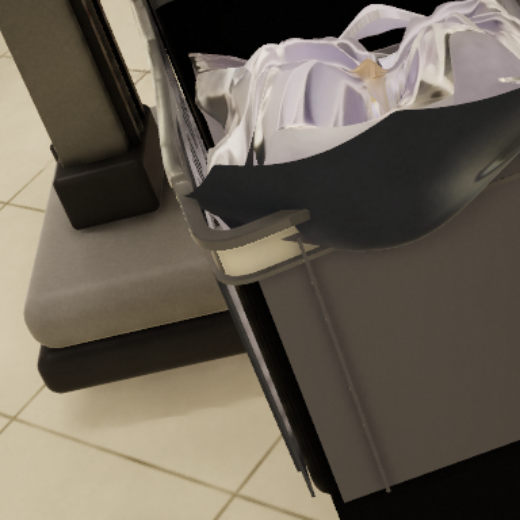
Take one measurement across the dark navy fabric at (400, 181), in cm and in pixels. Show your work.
Physical size ≈ 9.4 cm
Edge pixels: (380, 122), (420, 238)
Size in the image = √((420 - 380)² + (238 - 122)²) = 123 px
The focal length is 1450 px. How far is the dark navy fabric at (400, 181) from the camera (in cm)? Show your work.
Distance from the camera = focal length × physical size / size in the image = 1450 × 9.4 / 123 = 110.8 cm
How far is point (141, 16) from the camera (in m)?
1.430
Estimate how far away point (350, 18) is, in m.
1.570
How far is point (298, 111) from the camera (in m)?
1.170
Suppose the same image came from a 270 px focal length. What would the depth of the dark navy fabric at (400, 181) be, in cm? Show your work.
Distance from the camera = focal length × physical size / size in the image = 270 × 9.4 / 123 = 20.6 cm
